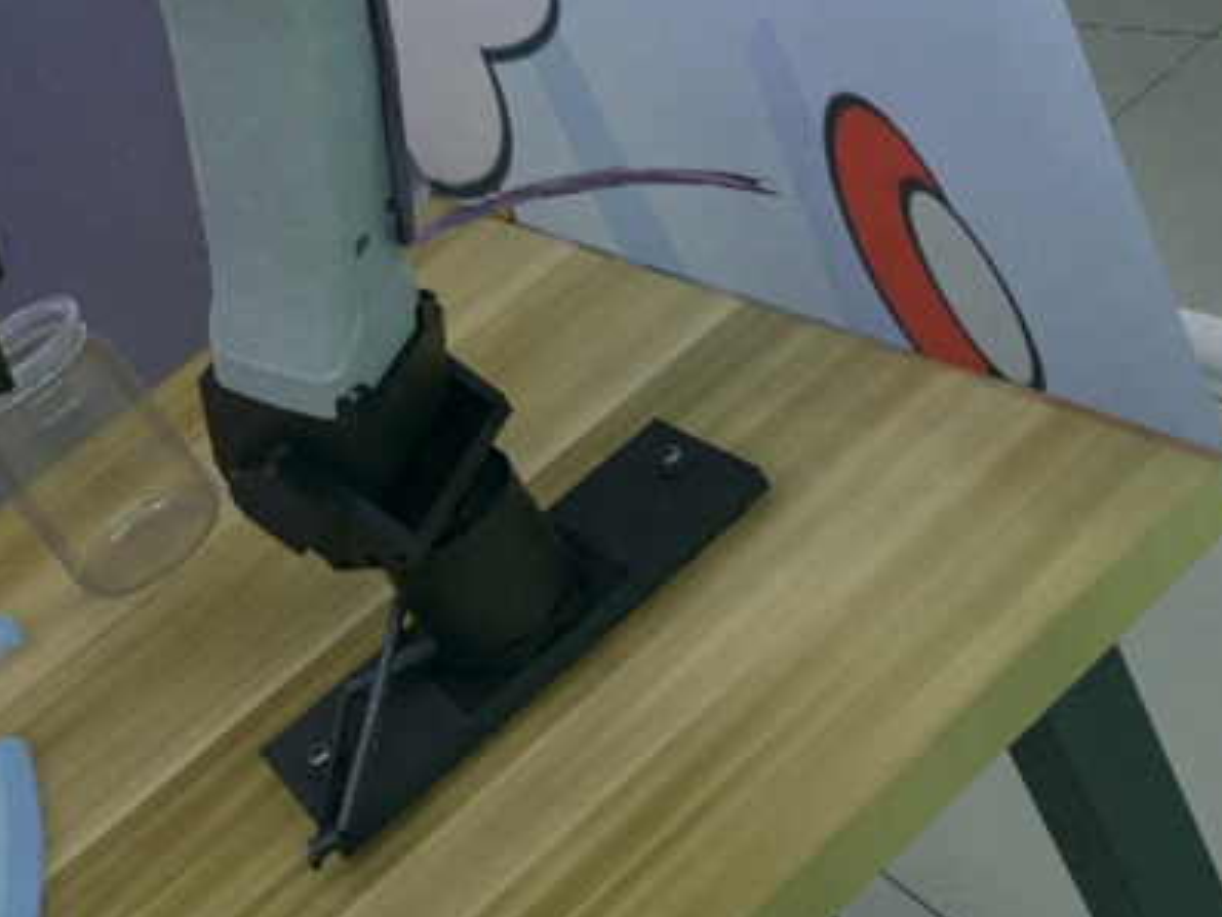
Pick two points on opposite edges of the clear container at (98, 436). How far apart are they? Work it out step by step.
True span ≈ 8.1 cm
Edges: (14, 504), (150, 395)
Span in the image = √((150 - 14)² + (504 - 395)²) = 174 px
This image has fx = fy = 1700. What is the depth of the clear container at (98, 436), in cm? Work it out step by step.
Depth = focal length × true span / span in the image = 1700 × 8.1 / 174 = 79.1 cm
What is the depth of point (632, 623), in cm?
63.0
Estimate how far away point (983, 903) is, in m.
1.36
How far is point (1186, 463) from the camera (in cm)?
56.0
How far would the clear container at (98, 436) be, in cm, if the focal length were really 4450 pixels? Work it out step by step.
Depth = focal length × true span / span in the image = 4450 × 8.1 / 174 = 207.2 cm
